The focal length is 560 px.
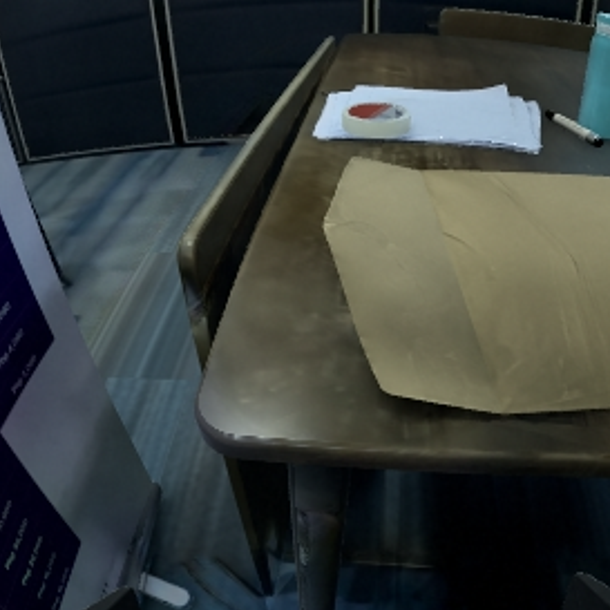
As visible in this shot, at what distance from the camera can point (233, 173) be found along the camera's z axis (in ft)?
2.023

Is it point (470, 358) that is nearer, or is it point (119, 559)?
point (470, 358)

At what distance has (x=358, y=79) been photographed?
1017 mm

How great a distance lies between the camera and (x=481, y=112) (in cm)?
81.9

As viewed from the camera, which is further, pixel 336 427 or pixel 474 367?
pixel 474 367

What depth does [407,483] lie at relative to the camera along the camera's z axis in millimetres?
1154

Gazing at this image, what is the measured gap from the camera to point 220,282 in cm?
57.8

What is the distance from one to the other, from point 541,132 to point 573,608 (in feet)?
2.697

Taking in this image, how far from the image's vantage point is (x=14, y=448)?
683 millimetres

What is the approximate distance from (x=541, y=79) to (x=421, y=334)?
3.066 feet

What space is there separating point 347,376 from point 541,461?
0.472ft

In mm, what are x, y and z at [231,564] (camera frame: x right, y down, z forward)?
(-155, 510, 1026)

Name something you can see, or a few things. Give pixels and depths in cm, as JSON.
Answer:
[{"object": "teal bottle", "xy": [595, 115], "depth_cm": 75.5}, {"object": "cream masking tape roll", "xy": [389, 128], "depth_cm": 72.2}, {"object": "brown envelope", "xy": [512, 320], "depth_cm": 42.1}]

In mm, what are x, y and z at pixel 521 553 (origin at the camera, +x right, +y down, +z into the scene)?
(436, 494, 991)

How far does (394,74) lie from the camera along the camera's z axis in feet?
3.424

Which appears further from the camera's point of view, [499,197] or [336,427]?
[499,197]

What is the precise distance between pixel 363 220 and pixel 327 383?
18.6cm

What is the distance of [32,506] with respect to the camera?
70.9 centimetres
